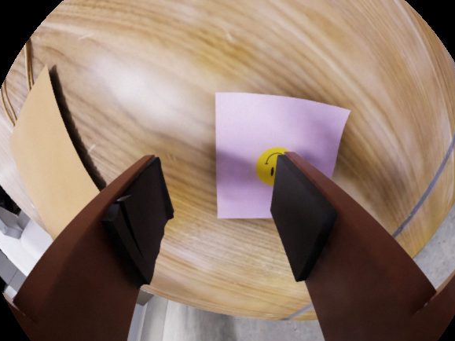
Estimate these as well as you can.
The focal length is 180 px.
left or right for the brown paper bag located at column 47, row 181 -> Left
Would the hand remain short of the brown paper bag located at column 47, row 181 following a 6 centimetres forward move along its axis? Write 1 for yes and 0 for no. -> 0
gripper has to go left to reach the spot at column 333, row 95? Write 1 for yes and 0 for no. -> 0
